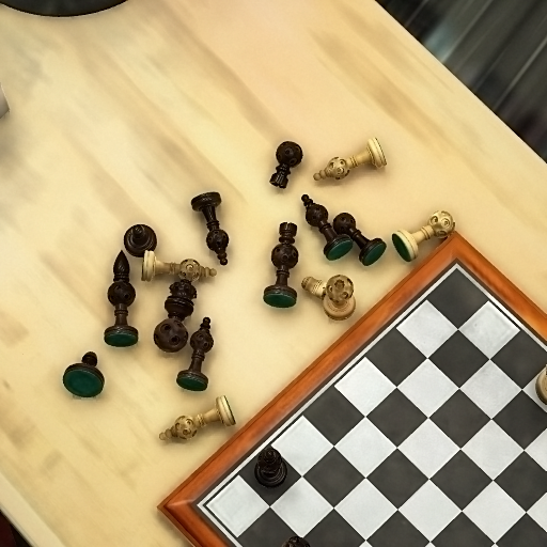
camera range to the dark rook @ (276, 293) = 1.70 metres
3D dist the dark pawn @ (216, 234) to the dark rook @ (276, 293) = 0.08 metres
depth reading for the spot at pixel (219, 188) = 1.77 metres
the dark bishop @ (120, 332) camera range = 1.69 metres
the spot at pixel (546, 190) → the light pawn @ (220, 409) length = 0.38 metres
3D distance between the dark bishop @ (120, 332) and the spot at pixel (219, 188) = 0.18 metres
